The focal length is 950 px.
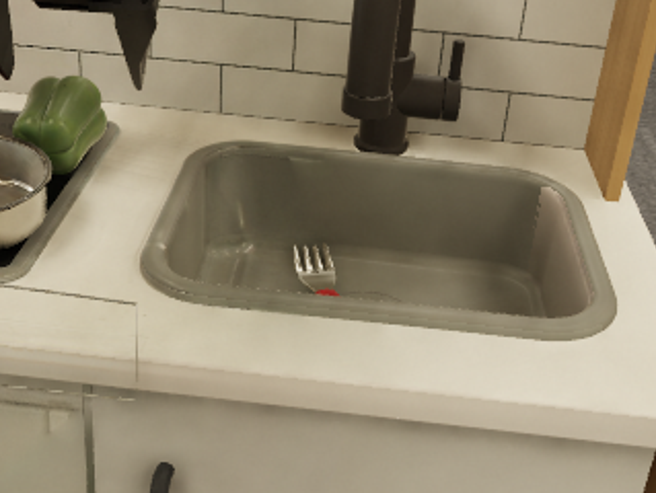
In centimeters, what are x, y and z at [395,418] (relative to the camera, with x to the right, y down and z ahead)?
(3.0, 7.5, 43.0)

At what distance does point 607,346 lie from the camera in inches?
18.10

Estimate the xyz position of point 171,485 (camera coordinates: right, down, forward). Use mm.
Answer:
(-76, 115, 470)

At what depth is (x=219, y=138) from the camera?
625 mm

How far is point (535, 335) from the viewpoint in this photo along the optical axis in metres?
0.458

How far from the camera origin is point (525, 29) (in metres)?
0.615

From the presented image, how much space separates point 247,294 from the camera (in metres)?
0.463

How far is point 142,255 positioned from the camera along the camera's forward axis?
0.487 m

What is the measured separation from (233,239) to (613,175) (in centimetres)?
24.5

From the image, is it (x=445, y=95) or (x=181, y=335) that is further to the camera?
(x=445, y=95)

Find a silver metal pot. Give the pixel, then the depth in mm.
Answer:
(3, 179), 536 mm

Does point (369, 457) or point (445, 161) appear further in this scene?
point (445, 161)

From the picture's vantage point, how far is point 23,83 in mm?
660

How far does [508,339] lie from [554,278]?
13.1cm

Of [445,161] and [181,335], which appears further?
[445,161]

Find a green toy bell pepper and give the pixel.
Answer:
(81, 120)

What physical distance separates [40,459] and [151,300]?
0.307 ft

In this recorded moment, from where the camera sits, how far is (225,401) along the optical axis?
1.448ft

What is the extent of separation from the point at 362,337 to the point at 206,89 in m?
0.272
